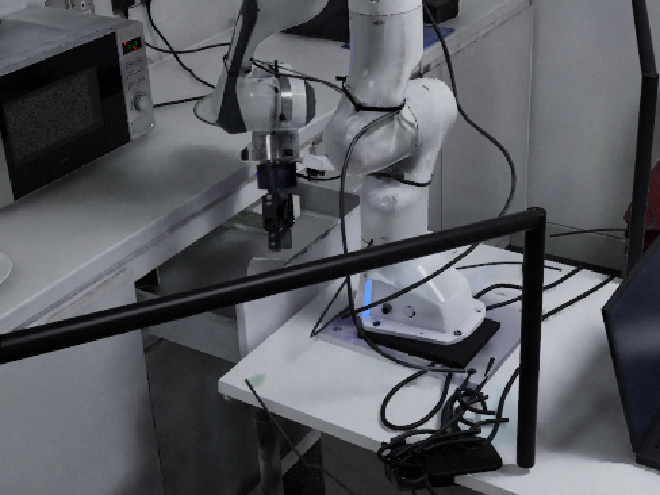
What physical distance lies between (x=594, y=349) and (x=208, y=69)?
1.278 m

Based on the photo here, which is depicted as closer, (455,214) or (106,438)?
(106,438)

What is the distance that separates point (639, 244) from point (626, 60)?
4.690 feet

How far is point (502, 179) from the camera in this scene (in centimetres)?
327.8

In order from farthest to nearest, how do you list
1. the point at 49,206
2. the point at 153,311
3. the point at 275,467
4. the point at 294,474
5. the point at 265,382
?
the point at 294,474 → the point at 49,206 → the point at 275,467 → the point at 265,382 → the point at 153,311

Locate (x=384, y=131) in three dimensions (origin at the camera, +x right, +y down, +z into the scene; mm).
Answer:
(82, -173, 1600)

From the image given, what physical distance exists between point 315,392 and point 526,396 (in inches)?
14.84

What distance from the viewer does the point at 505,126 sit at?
320.3 centimetres

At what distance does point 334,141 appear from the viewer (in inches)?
63.04

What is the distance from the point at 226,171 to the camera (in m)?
2.066

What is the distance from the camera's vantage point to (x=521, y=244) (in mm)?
3598

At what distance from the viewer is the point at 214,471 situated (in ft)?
7.390

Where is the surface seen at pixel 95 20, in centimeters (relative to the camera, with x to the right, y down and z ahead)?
(-47.6, -45.9, 213.6)

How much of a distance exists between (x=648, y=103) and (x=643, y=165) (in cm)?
11.0

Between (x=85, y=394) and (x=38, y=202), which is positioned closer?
(x=85, y=394)

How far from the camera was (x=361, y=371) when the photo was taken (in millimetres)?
1728

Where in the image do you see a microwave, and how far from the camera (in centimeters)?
(52, 85), 197.2 centimeters

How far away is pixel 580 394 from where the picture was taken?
164.9 cm
